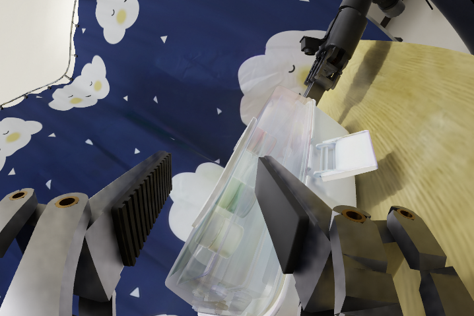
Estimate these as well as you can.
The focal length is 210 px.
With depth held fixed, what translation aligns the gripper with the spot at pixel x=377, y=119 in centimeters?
18.4 cm to the right, 3.4 cm up
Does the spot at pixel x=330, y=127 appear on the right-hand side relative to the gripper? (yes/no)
yes
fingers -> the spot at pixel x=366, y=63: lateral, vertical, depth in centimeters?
25.8 cm to the right, 13.3 cm up, 21.8 cm forward
